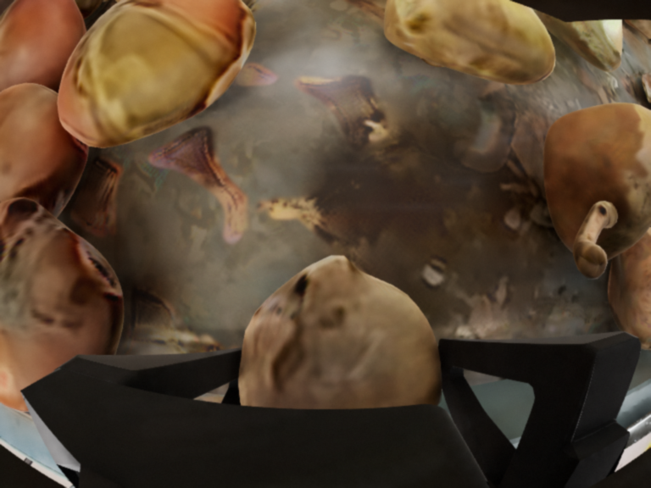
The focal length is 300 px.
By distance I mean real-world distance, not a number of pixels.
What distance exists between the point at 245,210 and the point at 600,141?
0.184m

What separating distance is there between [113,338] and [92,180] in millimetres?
111

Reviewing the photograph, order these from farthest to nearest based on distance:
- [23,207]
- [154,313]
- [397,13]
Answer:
[154,313] > [397,13] > [23,207]

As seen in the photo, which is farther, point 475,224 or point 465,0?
point 475,224

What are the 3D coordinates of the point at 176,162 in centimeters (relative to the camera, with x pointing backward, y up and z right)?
(-16.0, 4.8, -8.7)

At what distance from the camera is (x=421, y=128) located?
0.161m

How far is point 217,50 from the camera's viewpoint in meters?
0.110

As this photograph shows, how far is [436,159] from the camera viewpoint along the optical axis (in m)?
0.161

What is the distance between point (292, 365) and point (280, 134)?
0.125 m

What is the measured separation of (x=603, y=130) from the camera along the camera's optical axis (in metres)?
0.093

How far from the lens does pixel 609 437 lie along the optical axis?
3.5 cm

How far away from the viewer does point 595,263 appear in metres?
0.065

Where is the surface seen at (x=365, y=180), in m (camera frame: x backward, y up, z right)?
(-0.160, 0.034, 0.022)

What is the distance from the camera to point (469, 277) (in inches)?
6.19

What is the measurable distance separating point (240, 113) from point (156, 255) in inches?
3.78

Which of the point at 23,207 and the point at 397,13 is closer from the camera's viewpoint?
the point at 23,207

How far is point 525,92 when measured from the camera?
0.164 metres
